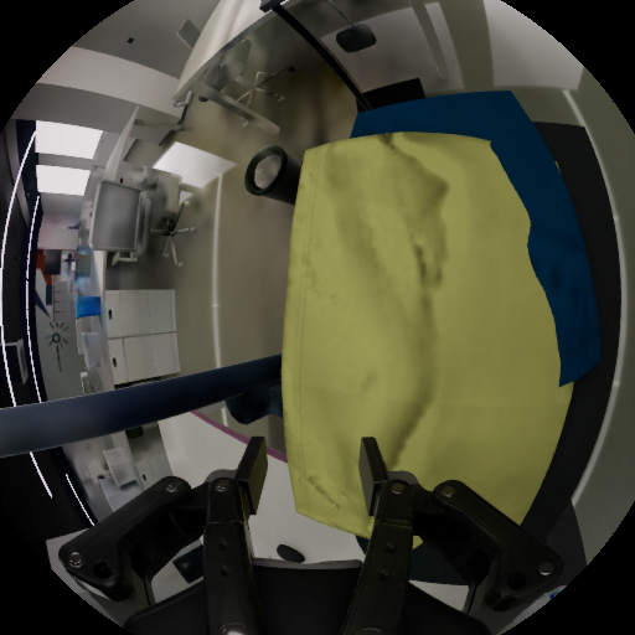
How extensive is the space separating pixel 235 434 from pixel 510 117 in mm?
709

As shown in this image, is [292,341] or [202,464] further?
[202,464]

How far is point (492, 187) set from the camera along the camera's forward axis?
12.4 cm

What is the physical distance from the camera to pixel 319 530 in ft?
1.345

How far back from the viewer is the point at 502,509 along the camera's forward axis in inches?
4.76

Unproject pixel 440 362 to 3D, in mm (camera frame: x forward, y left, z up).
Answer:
(145, -78, -29)

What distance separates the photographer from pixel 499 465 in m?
0.125

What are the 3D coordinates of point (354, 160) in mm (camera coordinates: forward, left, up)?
(172, -29, 124)

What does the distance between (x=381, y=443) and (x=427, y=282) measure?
120mm

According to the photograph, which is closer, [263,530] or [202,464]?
[263,530]

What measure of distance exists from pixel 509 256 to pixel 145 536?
0.718ft

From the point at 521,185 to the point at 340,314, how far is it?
0.162 meters

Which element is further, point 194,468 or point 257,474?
point 194,468

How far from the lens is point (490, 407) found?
0.129m

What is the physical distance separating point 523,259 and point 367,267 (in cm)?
10.8

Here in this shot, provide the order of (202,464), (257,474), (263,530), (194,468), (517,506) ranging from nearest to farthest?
(257,474) → (517,506) → (263,530) → (202,464) → (194,468)

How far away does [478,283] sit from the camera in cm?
13.4

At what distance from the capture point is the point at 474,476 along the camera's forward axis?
0.439ft

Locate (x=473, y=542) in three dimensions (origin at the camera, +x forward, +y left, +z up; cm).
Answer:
(4.5, -4.8, -6.9)

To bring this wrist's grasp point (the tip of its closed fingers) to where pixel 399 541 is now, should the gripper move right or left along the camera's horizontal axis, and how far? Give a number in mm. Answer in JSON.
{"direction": "right", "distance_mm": 24}

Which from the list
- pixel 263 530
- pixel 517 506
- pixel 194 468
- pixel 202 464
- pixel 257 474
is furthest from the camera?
pixel 194 468

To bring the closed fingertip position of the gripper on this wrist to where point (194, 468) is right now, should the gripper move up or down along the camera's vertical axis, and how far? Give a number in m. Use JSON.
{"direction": "down", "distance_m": 0.464}

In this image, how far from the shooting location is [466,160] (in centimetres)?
13.0

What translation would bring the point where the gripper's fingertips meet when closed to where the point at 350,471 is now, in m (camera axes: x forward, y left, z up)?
(0.065, -0.030, -0.061)

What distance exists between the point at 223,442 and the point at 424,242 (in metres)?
0.634

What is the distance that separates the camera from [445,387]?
143mm

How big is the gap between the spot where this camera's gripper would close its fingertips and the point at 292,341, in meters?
0.101
